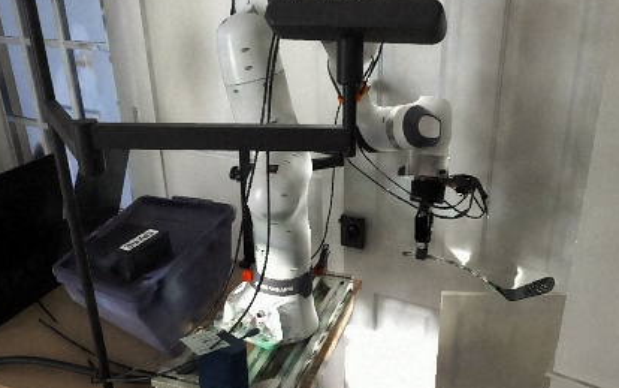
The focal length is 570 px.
Say how far the point at 139,231 is from the point at 522,363. Use meters. 0.96
Say how far the point at 145,30 is from the box at pixel 147,250. Use meters. 1.25
Say how far the point at 181,99 is from the point at 337,304. Use meters. 1.22
